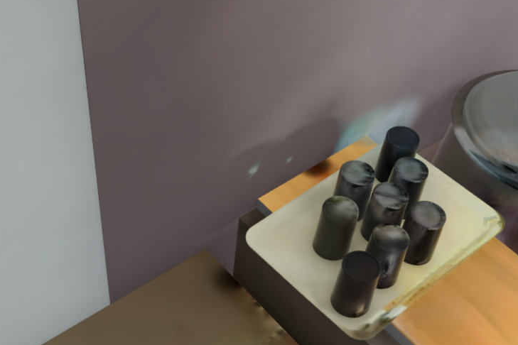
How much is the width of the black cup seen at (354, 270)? 0.2 ft
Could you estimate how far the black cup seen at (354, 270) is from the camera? 4.1 ft
